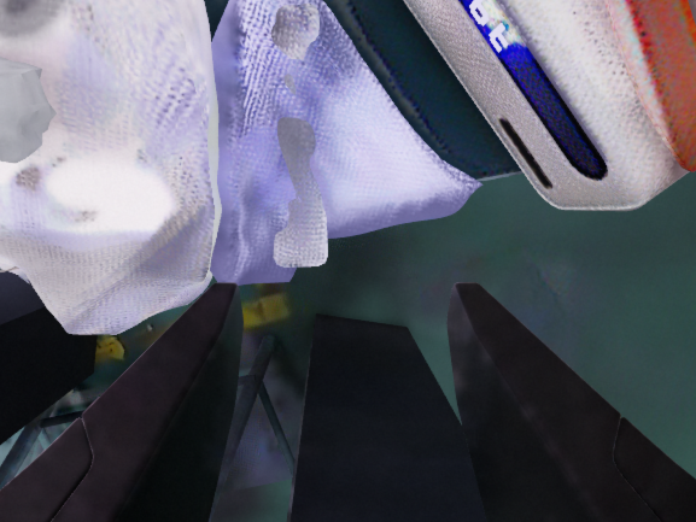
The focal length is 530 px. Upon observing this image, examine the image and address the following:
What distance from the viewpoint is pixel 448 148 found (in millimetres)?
247

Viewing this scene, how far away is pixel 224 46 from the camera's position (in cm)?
23.1

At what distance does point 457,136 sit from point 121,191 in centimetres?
14.9

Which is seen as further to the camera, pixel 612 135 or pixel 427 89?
pixel 427 89

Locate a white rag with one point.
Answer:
(389,165)

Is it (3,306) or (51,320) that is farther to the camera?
(51,320)

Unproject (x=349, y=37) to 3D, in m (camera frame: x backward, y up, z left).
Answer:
(-0.237, 0.101, 0.000)

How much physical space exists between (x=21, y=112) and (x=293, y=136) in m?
0.113

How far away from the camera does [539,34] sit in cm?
16.9

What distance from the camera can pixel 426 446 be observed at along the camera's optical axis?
41.6 centimetres

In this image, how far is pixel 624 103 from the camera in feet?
0.565

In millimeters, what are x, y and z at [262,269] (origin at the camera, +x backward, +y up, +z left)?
(-251, -4, 41)

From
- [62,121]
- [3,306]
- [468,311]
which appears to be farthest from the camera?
[3,306]

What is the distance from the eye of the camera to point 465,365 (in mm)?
84

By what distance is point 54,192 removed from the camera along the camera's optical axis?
0.184m

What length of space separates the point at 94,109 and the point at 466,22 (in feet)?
0.447

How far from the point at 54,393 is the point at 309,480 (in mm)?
487

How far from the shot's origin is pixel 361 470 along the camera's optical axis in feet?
1.192
